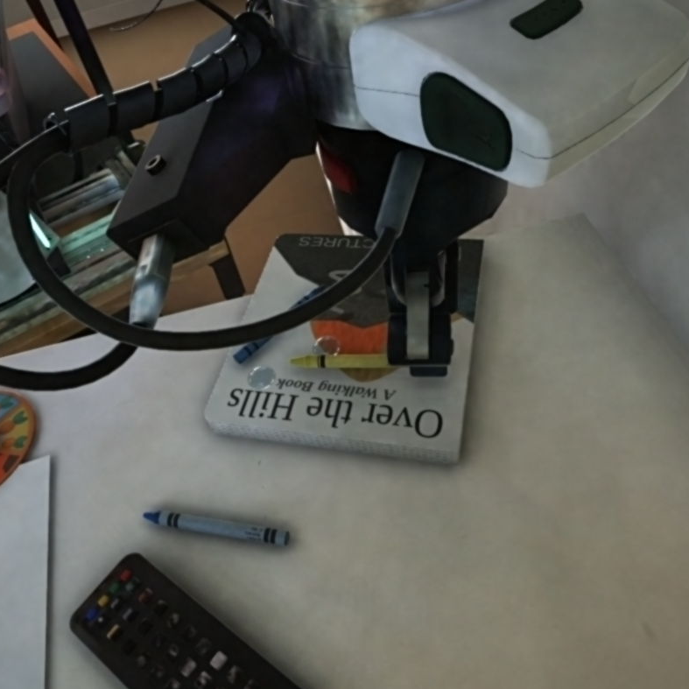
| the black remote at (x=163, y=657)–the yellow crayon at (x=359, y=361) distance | 19 centimeters |
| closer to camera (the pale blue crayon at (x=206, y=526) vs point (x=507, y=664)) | Point (x=507, y=664) |
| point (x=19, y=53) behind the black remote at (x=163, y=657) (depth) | 117 centimeters |
